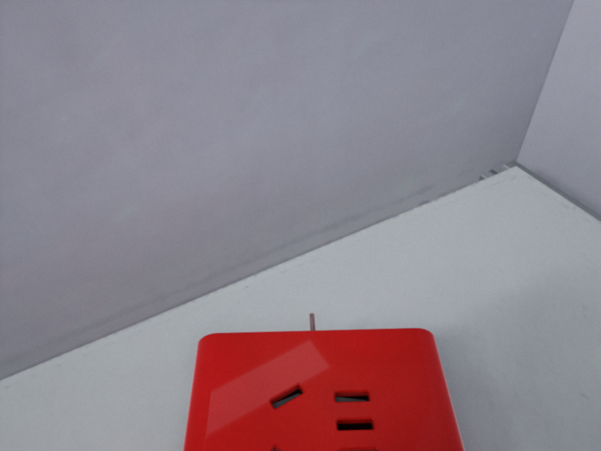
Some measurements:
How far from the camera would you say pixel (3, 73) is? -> 134 millimeters.
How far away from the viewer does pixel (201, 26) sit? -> 155 millimeters.
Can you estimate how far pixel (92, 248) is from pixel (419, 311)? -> 128 millimeters.
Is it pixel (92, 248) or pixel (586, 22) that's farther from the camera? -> Pixel (586, 22).
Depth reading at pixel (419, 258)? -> 223 millimeters.
